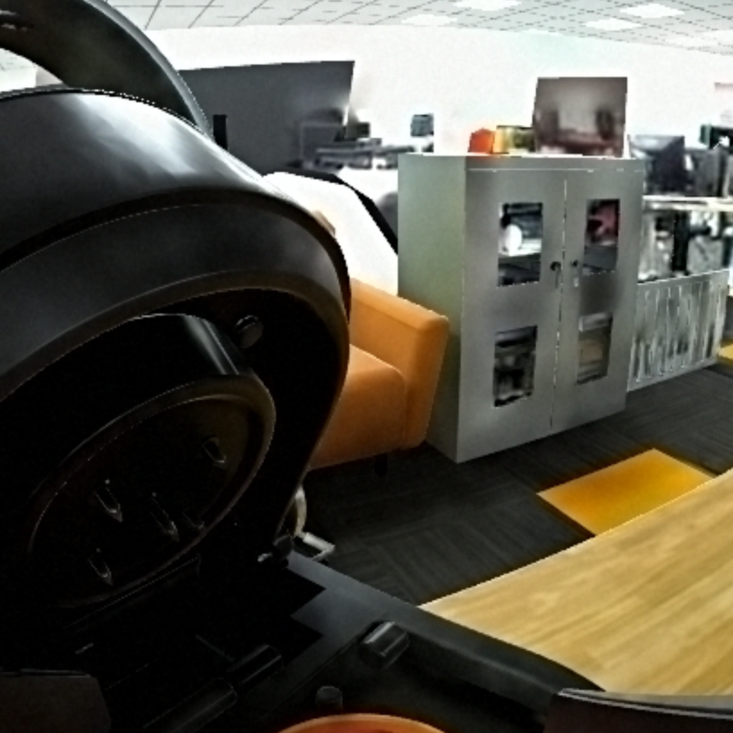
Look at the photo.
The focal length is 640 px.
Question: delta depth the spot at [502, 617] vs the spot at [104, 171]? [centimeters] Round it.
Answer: 45 cm

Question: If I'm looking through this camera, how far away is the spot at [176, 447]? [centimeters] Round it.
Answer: 9 cm

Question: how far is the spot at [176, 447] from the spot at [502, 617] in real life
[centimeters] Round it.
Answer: 49 cm

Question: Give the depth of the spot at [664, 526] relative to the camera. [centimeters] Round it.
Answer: 62 cm

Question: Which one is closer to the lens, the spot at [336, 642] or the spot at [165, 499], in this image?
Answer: the spot at [165, 499]

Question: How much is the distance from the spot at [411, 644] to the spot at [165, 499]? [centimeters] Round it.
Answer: 8 cm

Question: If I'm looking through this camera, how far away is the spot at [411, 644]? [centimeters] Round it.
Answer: 15 cm

